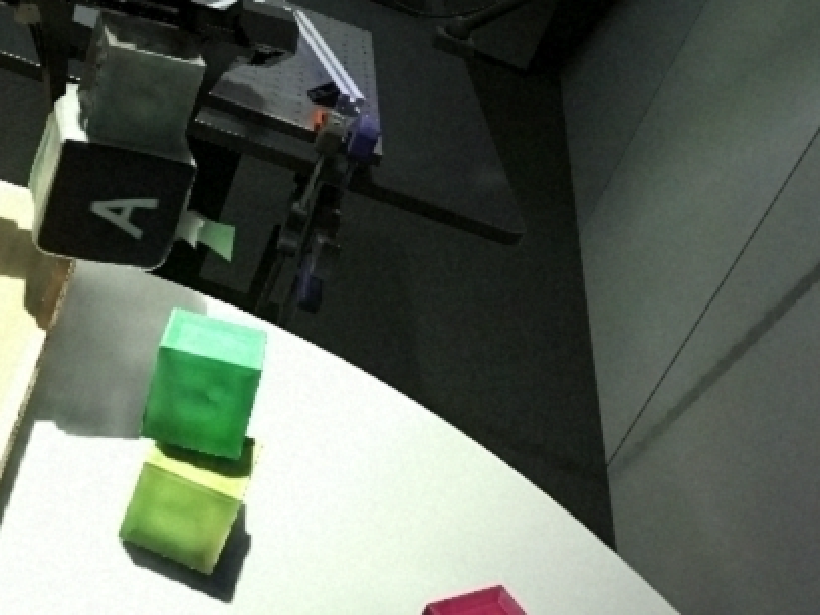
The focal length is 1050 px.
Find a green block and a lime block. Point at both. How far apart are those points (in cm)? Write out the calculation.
Green block: at (193, 396), depth ≈ 54.2 cm
Lime block: at (203, 495), depth ≈ 53.8 cm
Difference in the image plane ≈ 5.0 cm
Depth difference = 54.2 − 53.8 = 0.4 cm
Distance = √(difference in the image plane² + depth difference²) = √(5.0² + 0.4²) = 5.0 cm
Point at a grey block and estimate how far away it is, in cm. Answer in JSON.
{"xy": [157, 75], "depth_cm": 57.3}
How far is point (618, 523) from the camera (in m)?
1.988
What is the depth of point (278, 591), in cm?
56.2
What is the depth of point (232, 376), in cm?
53.9
